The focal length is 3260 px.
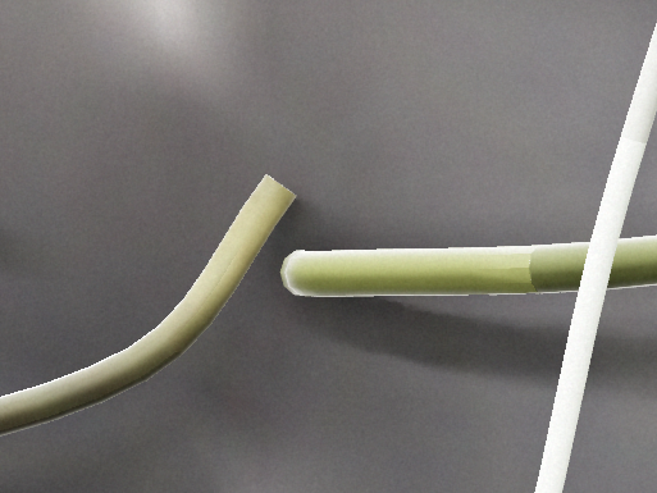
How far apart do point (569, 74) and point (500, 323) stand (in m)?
0.05

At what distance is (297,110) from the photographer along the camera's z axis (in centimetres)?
51.1

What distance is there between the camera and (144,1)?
0.52 meters

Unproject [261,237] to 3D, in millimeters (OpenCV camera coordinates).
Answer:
(-10, -1, 510)

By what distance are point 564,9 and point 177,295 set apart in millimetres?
90

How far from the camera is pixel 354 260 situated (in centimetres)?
49.3

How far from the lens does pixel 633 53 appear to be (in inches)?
19.25

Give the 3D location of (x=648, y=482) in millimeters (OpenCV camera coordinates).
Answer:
(51, 38, 522)

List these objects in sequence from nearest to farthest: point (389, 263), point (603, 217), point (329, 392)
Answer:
point (603, 217), point (389, 263), point (329, 392)

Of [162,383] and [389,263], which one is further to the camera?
[162,383]

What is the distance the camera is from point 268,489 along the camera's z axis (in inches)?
21.36

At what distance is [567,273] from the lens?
47.1cm

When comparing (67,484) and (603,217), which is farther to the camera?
(67,484)

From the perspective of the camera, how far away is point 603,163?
499 mm

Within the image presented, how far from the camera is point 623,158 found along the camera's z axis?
1.364ft

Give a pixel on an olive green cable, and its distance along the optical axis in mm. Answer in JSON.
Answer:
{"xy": [556, 273], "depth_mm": 472}

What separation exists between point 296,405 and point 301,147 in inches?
1.81

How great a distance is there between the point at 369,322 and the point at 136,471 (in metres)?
0.06
